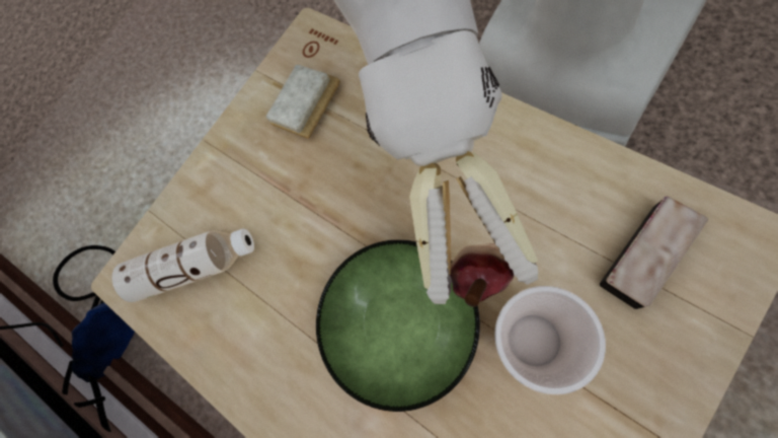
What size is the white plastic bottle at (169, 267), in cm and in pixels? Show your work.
Actual span ≈ 18.2 cm
Opposite edges: (112, 287), (231, 246)
Apparent span = √((231 - 112)² + (287 - 246)²) = 126 px
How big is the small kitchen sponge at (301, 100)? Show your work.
Actual span ≈ 11.0 cm
Opposite edges: (285, 130), (318, 71)
Apparent span = √((318 - 285)² + (130 - 71)²) = 68 px
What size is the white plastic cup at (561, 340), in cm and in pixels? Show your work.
Actual span ≈ 10.2 cm
Opposite edges: (495, 340), (605, 340)
Apparent span = 605 - 495 = 110 px
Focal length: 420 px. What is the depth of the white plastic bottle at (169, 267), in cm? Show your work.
Depth = focal length · actual span / apparent span = 420 · 18.2 / 126 = 60.7 cm
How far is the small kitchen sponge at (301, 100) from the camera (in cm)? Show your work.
Depth = focal length · actual span / apparent span = 420 · 11.0 / 68 = 67.9 cm
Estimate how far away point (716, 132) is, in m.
0.988
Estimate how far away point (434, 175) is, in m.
0.288
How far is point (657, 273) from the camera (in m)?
0.480
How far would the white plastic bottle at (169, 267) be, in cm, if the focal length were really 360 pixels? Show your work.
Depth = focal length · actual span / apparent span = 360 · 18.2 / 126 = 52.0 cm
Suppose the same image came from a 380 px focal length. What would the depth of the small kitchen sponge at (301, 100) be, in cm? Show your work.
Depth = focal length · actual span / apparent span = 380 · 11.0 / 68 = 61.5 cm
